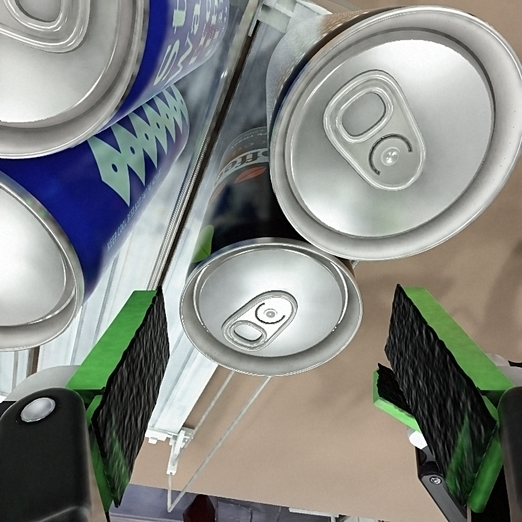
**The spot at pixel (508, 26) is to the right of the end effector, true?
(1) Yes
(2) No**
(1) Yes

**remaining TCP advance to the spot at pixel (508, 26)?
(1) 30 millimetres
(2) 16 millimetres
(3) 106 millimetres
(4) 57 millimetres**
(3) 106 millimetres

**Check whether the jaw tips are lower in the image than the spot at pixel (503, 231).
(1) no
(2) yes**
(2) yes

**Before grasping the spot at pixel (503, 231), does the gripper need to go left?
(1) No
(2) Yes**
(1) No

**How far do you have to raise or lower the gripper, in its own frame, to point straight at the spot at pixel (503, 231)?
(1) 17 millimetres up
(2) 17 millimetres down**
(2) 17 millimetres down

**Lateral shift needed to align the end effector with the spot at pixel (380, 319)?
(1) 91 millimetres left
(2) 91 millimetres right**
(2) 91 millimetres right

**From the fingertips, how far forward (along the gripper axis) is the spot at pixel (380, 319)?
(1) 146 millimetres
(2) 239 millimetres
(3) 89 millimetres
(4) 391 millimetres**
(1) 146 millimetres

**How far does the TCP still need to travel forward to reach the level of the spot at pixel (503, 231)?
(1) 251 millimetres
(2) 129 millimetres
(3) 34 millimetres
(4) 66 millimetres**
(2) 129 millimetres

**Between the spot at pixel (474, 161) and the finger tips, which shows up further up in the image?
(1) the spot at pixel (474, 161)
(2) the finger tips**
(1) the spot at pixel (474, 161)

